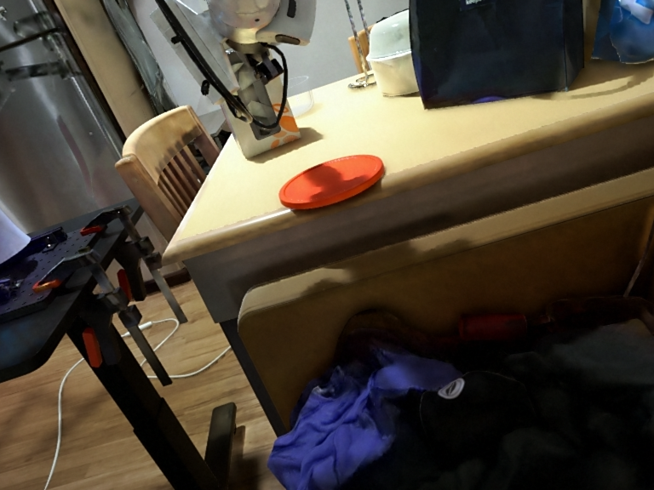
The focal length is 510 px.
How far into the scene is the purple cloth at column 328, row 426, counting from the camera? In camera coordinates, the purple cloth at column 328, row 426 has a depth of 60.8 cm.
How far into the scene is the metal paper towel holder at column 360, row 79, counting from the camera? In camera coordinates, the metal paper towel holder at column 360, row 79 has a depth of 135.1 cm.
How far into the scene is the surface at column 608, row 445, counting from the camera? In camera coordinates, the surface at column 608, row 445 has a depth of 44.8 cm.
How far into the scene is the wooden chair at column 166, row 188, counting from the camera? In camera coordinates, the wooden chair at column 166, row 188 has a depth of 102.2 cm.
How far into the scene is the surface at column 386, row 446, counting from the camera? In camera coordinates, the surface at column 386, row 446 has a depth of 53.6 cm.
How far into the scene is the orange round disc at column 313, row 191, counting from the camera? In camera coordinates, the orange round disc at column 313, row 191 has a depth of 70.7 cm.
